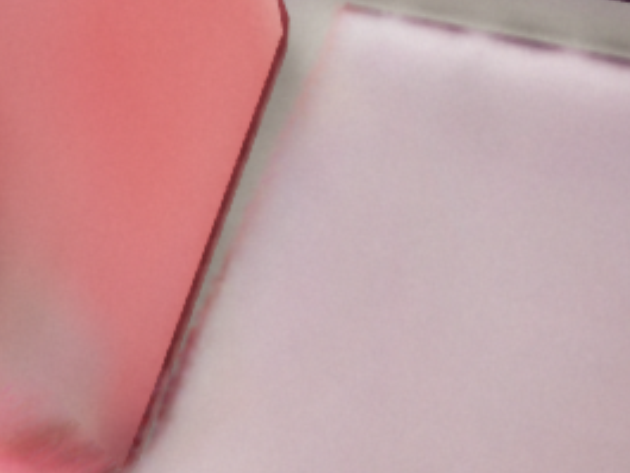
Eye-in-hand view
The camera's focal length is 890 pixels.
Q: What is the distance between the camera and point [158, 58]? No need to be exact.
A: 0.09 m
Q: From this vantage point, how far off is point [141, 267]? No need to be exact.
A: 0.11 m
Q: Okay, point [63, 257] versus point [250, 141]: which one's closer to the camera?
A: point [63, 257]
Q: Estimate depth: point [110, 103]. No need to be exact.
A: 0.09 m
Q: Find the distance between point [70, 86] and the camera. No need to be exact.
A: 0.08 m
Q: Checking: how far is point [82, 124] from my camera right now? No need to be exact.
A: 0.08 m
